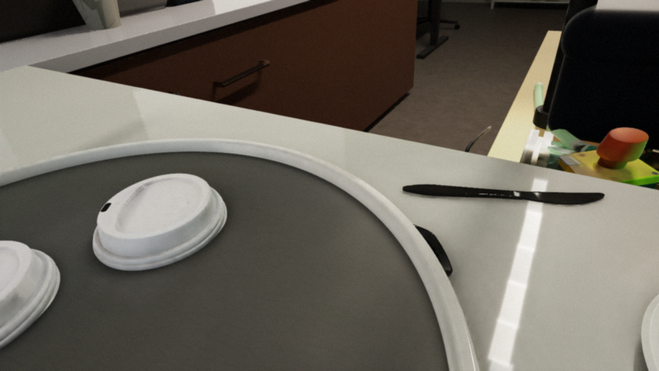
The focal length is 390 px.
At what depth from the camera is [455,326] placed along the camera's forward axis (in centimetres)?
18.8

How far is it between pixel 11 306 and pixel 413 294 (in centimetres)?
22.0

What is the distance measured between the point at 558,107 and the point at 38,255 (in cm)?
71.2

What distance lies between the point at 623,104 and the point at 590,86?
0.052 metres

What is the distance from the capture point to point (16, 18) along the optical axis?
0.986 m

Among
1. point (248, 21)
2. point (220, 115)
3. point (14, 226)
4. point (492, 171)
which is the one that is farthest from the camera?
point (248, 21)

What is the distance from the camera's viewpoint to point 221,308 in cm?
22.0

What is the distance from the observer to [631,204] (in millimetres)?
311

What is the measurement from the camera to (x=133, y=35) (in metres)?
0.978

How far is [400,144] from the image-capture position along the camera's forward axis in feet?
1.368

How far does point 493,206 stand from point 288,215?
0.546 feet

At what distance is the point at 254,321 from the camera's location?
21.2 centimetres

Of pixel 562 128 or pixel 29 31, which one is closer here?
pixel 562 128

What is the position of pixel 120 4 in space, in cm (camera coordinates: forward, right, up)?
(119.6, -63.7, 55.1)

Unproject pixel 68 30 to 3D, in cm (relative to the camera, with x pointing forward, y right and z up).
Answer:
(109.9, -73.0, 43.4)

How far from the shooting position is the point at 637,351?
8.22 inches

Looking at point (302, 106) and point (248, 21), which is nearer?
point (248, 21)
